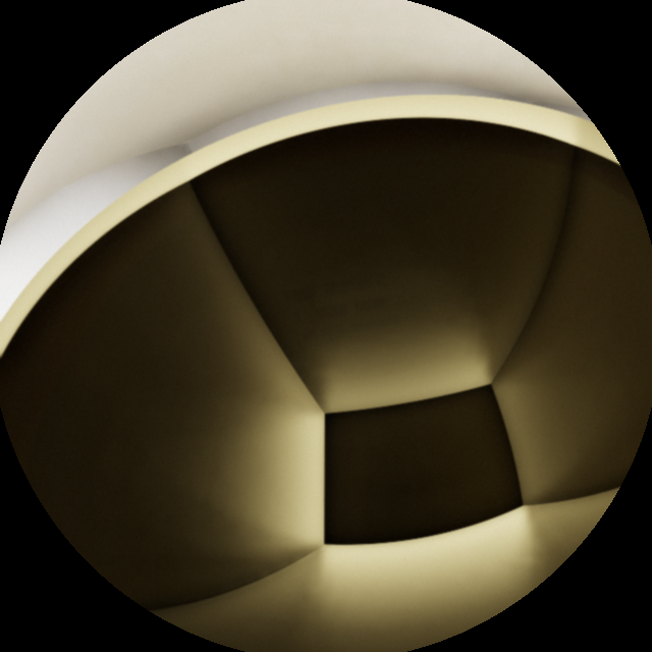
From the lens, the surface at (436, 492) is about 10cm away.
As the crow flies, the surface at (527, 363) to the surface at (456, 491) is 8cm.
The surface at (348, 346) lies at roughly 10cm from the camera.
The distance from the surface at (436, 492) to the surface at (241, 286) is 14cm.
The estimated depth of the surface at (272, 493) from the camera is 6cm.
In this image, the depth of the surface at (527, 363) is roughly 9cm.
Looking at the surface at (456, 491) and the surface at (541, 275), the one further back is the surface at (456, 491).
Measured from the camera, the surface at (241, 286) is 7cm away.
